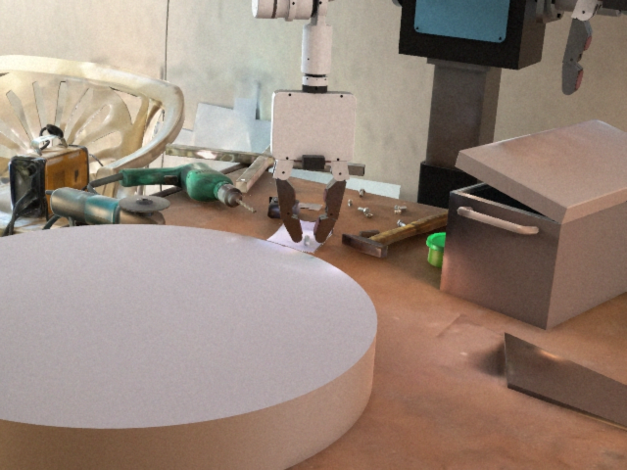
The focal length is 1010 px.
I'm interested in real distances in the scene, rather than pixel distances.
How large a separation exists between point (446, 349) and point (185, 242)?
17.98 inches

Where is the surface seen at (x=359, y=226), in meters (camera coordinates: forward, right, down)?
(2.080, 0.094, -0.017)

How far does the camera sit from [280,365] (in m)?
1.250

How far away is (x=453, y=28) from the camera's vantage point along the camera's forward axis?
220.9cm

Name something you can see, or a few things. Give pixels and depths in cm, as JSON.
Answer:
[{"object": "grey metal toolbox", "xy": [527, 260], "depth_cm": 162.8}, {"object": "green electric drill", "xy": [222, 190], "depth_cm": 209.8}, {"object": "white plastic chair", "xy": [23, 73], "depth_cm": 338.8}, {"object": "yellow handled hammer", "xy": [379, 242], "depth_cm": 194.2}, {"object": "metal plate", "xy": [574, 382], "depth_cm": 144.0}]

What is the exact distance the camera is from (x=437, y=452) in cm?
125.3

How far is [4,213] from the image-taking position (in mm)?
3026

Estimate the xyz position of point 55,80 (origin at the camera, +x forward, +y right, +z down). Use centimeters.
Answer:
(333.7, -85.1, -50.9)

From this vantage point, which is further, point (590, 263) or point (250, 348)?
point (590, 263)

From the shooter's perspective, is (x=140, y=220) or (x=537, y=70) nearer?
(x=140, y=220)

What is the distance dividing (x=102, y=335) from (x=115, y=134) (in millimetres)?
2530

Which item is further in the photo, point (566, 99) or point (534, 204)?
point (566, 99)

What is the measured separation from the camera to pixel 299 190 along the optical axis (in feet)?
7.558

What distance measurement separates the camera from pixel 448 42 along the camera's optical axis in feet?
7.307

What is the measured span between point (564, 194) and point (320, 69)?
0.511 meters

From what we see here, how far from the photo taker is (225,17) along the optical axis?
328.8 centimetres

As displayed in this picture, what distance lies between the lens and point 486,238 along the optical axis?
1.675 m

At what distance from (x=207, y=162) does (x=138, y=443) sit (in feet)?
7.841
